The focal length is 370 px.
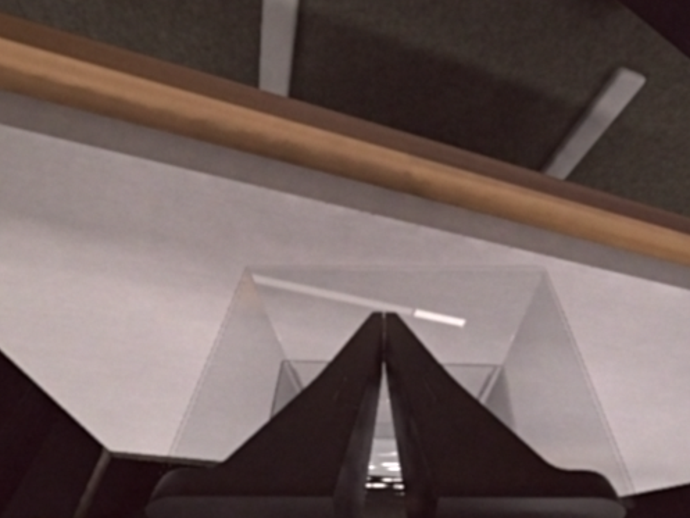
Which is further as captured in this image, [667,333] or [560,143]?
[560,143]

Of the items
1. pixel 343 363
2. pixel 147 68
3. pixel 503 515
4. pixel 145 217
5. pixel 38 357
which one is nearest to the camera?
pixel 503 515

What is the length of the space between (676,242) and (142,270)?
276 mm

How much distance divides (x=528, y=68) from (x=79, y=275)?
2.738 feet

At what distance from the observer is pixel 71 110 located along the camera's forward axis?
0.16m

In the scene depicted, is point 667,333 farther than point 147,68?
Yes

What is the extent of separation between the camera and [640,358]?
0.23 m

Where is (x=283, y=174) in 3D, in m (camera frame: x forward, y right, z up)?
(0.161, -0.024, 0.035)

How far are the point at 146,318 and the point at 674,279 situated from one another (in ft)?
0.98

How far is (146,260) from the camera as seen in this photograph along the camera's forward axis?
0.20m

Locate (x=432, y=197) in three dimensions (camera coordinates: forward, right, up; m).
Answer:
(0.172, 0.042, 0.029)

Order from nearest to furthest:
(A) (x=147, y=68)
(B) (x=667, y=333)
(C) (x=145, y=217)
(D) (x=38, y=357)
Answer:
(A) (x=147, y=68) → (C) (x=145, y=217) → (B) (x=667, y=333) → (D) (x=38, y=357)

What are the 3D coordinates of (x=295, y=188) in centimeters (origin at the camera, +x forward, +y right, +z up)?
(15.7, -1.9, 2.9)

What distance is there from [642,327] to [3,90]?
0.32 metres

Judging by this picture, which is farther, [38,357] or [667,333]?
[38,357]

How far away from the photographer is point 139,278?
0.21m

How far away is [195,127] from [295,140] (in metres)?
0.04

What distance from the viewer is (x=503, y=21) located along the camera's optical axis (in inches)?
26.82

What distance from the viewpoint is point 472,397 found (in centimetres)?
7.2

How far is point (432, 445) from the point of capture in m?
0.06

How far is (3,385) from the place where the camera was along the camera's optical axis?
1.31 meters

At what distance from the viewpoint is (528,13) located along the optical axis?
66.6cm

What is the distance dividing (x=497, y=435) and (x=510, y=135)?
0.92 m
